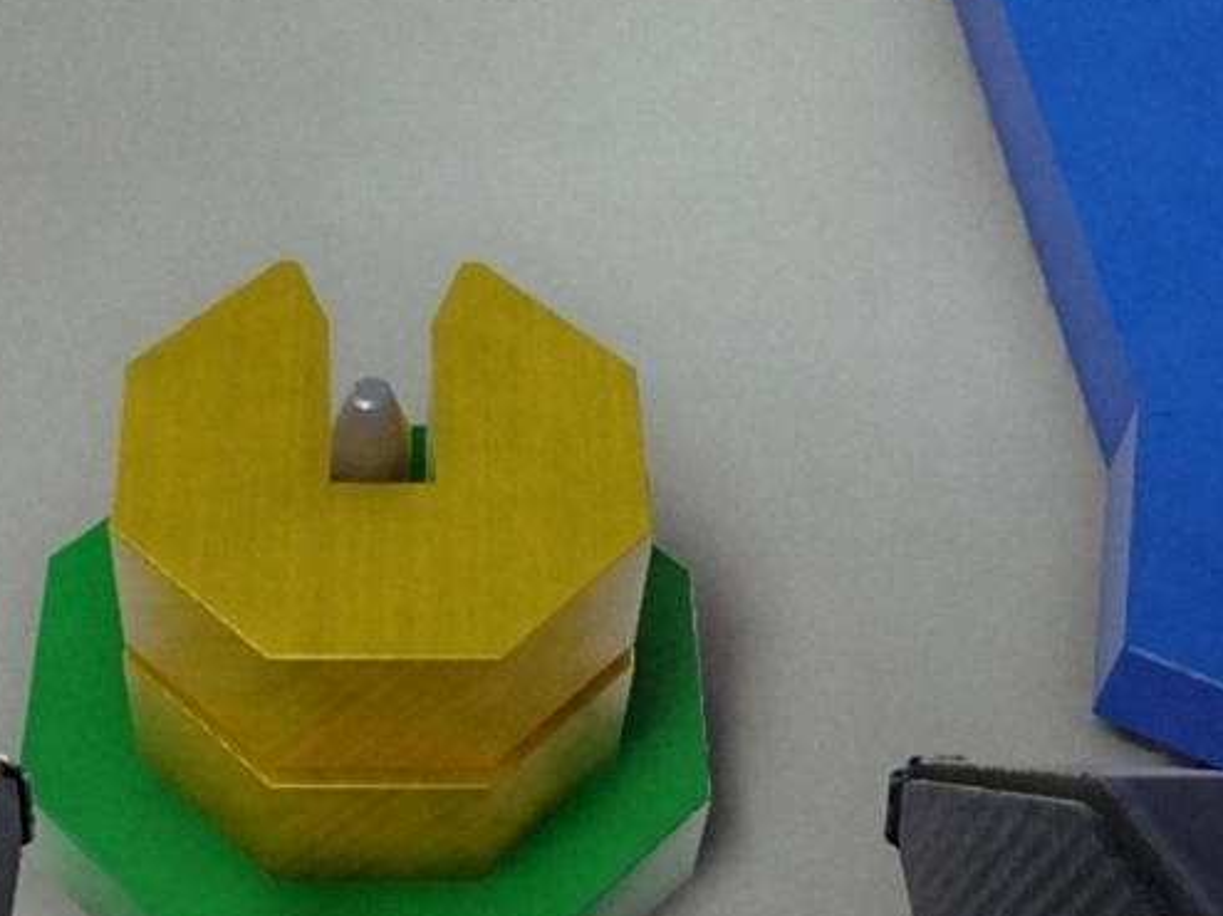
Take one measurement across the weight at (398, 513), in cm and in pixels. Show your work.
Physical span ≈ 3.6 cm
Opposite edges: (111, 513), (650, 513)
Apparent span = 650 - 111 = 539 px
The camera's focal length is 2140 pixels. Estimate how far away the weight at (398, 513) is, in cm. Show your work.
Distance from the camera = focal length · physical span / apparent span = 2140 · 3.6 / 539 = 14.3 cm
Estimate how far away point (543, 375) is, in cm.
15.0
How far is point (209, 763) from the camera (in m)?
0.15
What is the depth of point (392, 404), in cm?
14.1
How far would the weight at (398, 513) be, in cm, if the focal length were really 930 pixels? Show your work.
Distance from the camera = focal length · physical span / apparent span = 930 · 3.6 / 539 = 6.2 cm
